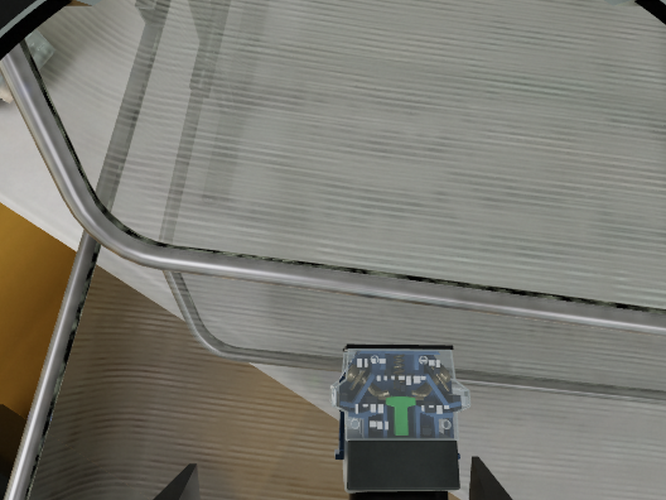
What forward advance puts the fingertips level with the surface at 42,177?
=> roughly 17.2 centimetres
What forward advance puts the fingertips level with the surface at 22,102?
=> roughly 1.0 centimetres
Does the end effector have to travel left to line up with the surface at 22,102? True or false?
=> true
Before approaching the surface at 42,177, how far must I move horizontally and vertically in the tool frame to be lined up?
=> left 17.2 centimetres / up 3.1 centimetres
